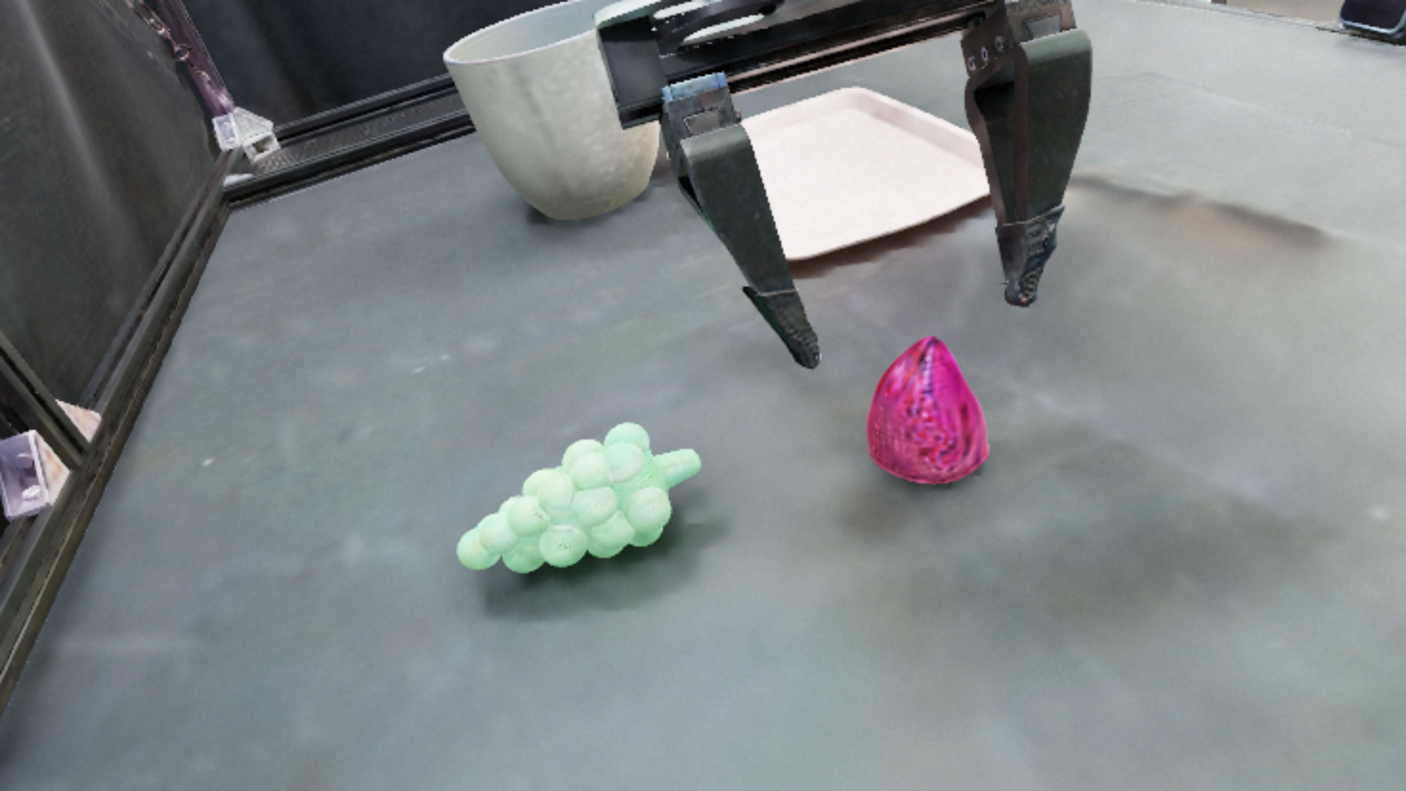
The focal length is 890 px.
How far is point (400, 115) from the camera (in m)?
0.920
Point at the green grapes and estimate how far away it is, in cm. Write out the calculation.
Pixel: (600, 482)
Edge pixels: (458, 556), (699, 458)
Span in the image = sqrt((699 - 458)**2 + (556 - 458)**2) = 260 px
True span ~ 8.8 cm
Depth = focal length * true span / span in the image = 890 * 8.8 / 260 = 30.1 cm
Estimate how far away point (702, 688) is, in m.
0.260
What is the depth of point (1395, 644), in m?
0.222
